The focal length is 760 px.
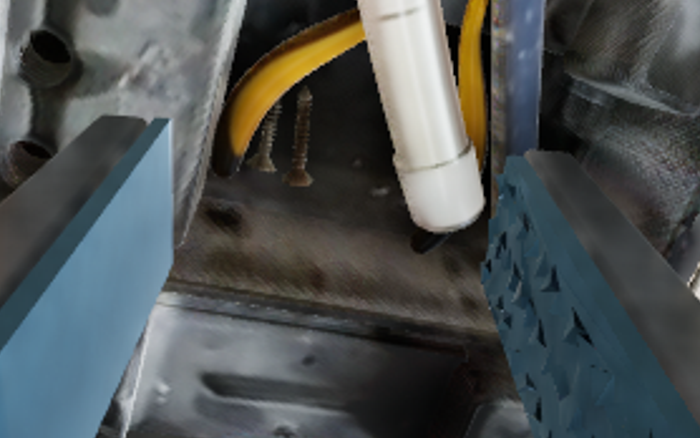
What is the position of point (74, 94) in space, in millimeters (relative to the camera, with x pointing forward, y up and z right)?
(165, 27, -61)

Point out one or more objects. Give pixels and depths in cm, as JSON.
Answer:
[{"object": "yellow handled pliers", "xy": [242, 117], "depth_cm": 19.5}, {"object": "brown screw", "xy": [305, 179], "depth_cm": 21.4}, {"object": "blue carpenter pencil", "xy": [514, 89], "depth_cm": 19.6}]

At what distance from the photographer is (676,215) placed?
195 mm

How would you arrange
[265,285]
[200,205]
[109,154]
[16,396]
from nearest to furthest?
1. [16,396]
2. [109,154]
3. [265,285]
4. [200,205]

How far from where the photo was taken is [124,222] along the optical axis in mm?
73

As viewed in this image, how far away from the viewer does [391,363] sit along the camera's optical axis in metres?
0.19

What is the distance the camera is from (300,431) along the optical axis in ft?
0.65

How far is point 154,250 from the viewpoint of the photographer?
87 millimetres

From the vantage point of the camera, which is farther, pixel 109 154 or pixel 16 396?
pixel 109 154

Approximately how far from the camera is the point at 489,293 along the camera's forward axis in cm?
9.3

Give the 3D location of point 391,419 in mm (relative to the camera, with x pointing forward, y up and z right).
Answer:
(201, -53, 11)

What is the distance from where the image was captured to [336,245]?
216 millimetres

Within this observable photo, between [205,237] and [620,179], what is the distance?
0.12 meters

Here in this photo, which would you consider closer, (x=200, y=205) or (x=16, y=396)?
(x=16, y=396)

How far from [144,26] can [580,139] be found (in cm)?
13.3

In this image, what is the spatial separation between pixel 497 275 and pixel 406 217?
0.457 feet

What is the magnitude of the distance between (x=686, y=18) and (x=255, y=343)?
128mm

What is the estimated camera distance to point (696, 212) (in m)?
0.19
